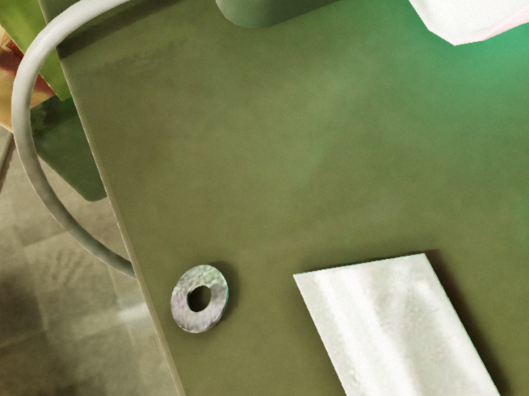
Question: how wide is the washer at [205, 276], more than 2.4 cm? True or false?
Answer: false

